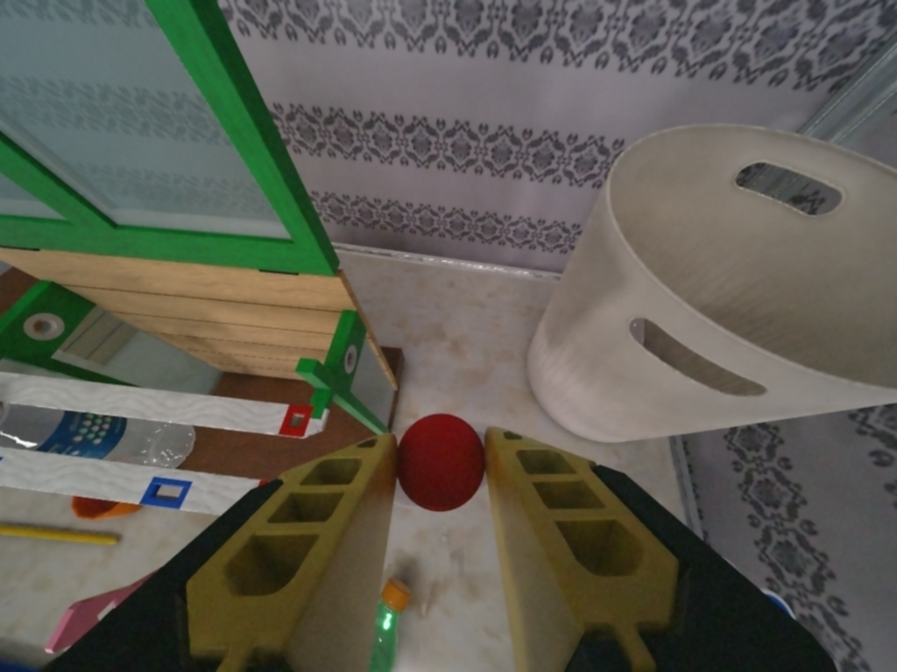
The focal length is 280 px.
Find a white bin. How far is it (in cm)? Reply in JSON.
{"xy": [796, 282], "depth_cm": 29.2}
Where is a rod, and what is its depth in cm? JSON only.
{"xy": [112, 539], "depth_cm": 34.0}
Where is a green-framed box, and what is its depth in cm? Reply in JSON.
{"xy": [256, 416], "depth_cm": 19.2}
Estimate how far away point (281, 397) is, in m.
0.425
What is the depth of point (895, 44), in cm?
24.1
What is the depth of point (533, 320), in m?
0.504
